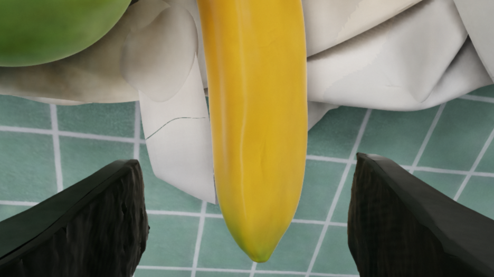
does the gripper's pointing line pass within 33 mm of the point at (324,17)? No
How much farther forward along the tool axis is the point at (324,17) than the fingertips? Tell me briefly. Around 61 mm forward.
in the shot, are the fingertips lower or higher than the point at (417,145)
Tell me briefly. The fingertips are lower in the shot.
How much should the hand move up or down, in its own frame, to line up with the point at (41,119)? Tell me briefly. It's 15 mm down.
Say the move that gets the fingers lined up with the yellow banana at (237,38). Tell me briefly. 2 mm left and 35 mm up in the tool frame.
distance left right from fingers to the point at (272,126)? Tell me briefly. 9 mm right, roughly.
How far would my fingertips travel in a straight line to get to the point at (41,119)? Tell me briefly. Estimated at 134 mm.
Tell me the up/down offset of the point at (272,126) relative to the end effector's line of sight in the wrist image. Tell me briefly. It's 9 mm up.
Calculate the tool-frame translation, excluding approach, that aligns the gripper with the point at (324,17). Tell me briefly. Move the gripper 28 mm right and 37 mm up.
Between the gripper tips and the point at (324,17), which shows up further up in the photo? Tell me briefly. In the photo, the point at (324,17) appears further up.
